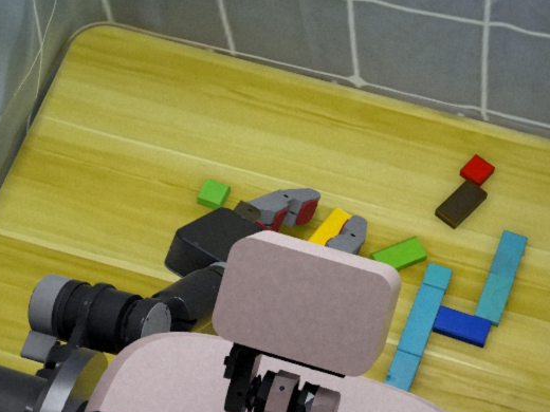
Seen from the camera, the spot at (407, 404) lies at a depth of 4 feet.
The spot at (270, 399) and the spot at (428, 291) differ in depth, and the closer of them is the spot at (270, 399).
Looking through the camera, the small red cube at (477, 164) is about 7 feet away.
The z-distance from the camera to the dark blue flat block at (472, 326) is 6 feet.
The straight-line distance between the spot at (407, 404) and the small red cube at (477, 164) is 3 feet.
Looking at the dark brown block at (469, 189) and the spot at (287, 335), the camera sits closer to the spot at (287, 335).
